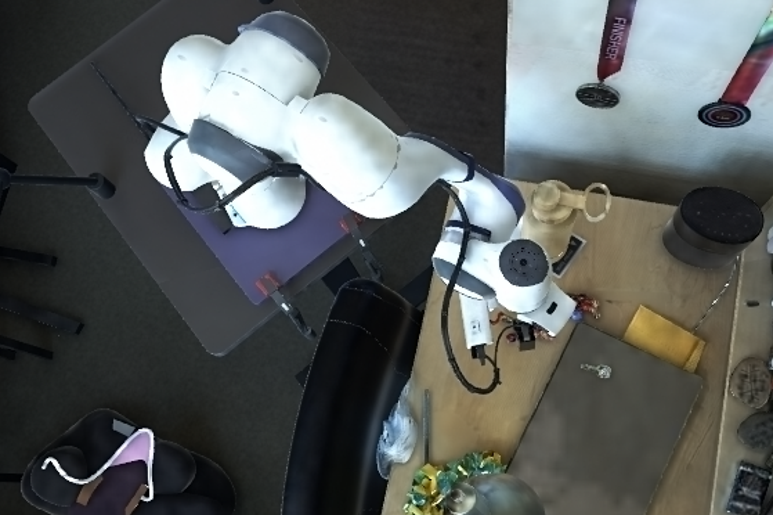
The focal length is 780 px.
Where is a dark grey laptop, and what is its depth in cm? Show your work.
Location: (604, 447)
Opposite edges: (533, 409), (664, 470)
Span in pixels = √((664 - 533)² + (470 - 409)²) = 145 px
Physical span ≈ 25.0 cm
Distance = focal length · physical span / span in pixels = 780 · 25.0 / 145 = 134.5 cm
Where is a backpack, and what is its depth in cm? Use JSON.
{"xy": [177, 496], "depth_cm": 202.1}
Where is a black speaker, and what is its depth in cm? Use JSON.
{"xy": [714, 222], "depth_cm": 134.0}
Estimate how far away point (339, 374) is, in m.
1.339
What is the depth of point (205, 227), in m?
1.588
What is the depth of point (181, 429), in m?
2.266
